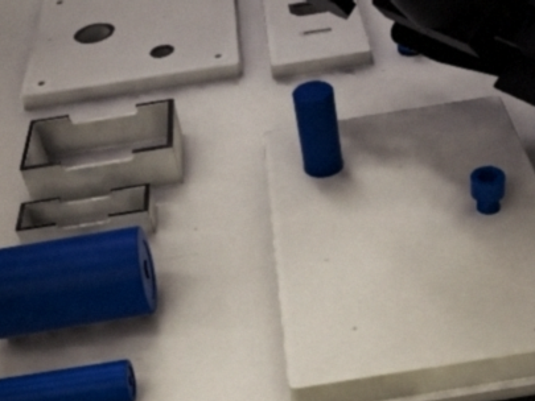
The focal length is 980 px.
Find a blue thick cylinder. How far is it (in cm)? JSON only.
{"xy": [40, 304], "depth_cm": 34.9}
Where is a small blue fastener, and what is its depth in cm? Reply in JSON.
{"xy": [482, 182], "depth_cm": 36.2}
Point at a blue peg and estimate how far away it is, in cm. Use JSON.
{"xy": [326, 140], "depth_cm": 39.1}
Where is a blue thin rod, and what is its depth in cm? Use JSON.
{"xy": [36, 392], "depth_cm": 32.8}
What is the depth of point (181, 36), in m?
0.52
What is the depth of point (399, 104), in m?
0.46
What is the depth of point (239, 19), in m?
0.54
